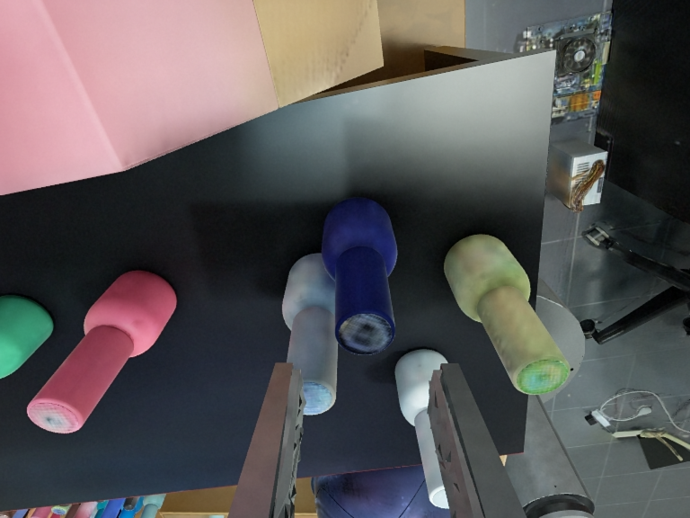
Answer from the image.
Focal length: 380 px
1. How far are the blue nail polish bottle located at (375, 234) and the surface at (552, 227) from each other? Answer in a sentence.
The blue nail polish bottle located at (375, 234) and the surface at (552, 227) sit about 1.346 metres from each other.
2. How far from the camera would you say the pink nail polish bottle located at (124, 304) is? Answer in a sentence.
The pink nail polish bottle located at (124, 304) lies at roughly 0.168 metres from the camera.
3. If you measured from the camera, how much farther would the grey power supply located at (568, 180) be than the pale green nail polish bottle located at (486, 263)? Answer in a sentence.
How much farther the grey power supply located at (568, 180) is than the pale green nail polish bottle located at (486, 263) from the camera: 0.907 metres.
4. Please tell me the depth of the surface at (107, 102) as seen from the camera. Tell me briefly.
The depth of the surface at (107, 102) is 0.082 metres.
